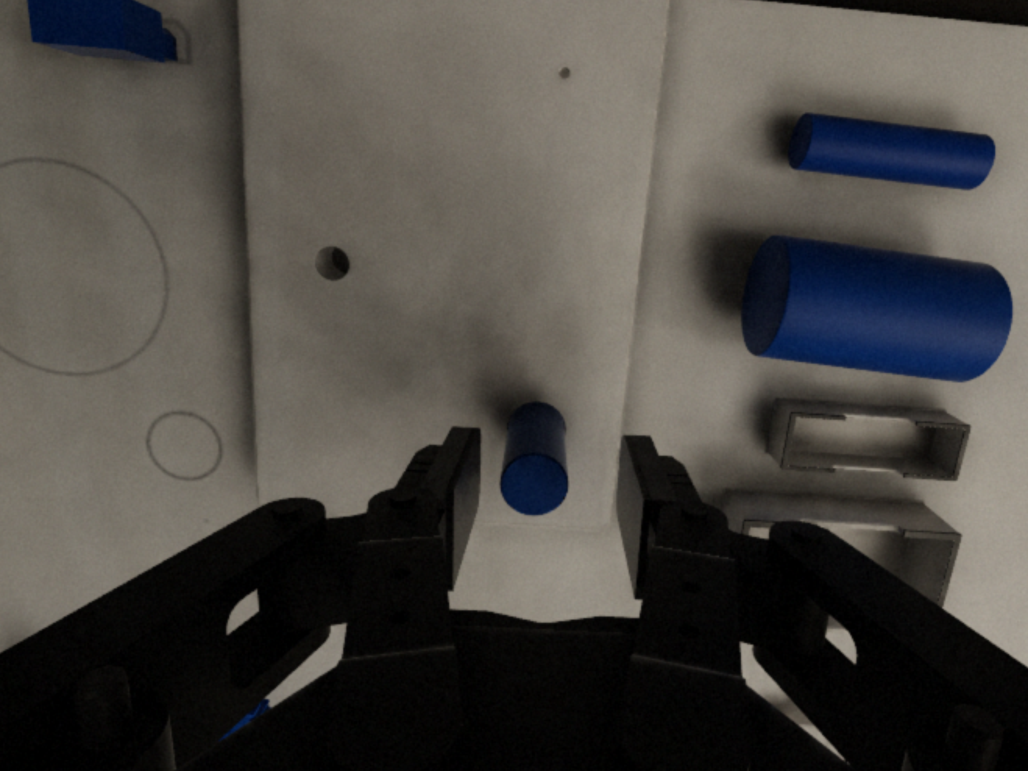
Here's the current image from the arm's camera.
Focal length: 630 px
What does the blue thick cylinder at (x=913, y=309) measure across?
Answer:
roughly 0.032 meters
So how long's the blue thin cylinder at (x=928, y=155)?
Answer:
Looks like 0.052 meters.
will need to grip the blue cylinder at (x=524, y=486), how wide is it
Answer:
It measures about 0.015 meters.
